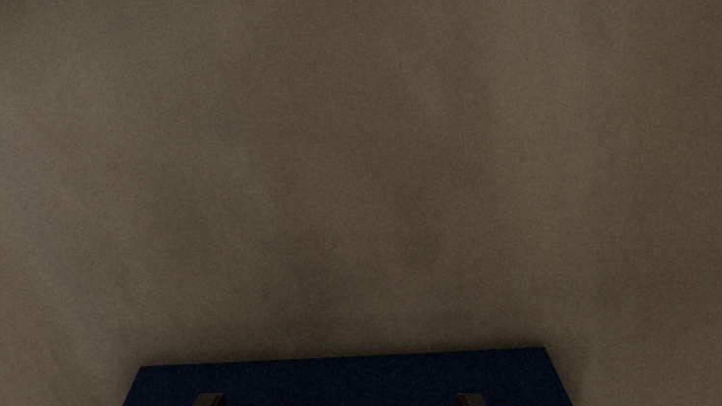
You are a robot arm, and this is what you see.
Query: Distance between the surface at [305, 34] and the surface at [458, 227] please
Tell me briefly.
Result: Estimated: 8.2 centimetres.
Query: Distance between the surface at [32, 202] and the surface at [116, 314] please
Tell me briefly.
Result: Estimated: 4.9 centimetres.
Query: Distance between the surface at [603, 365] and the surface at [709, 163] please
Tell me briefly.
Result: Estimated: 8.8 centimetres.
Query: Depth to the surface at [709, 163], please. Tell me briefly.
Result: Approximately 20.7 centimetres.
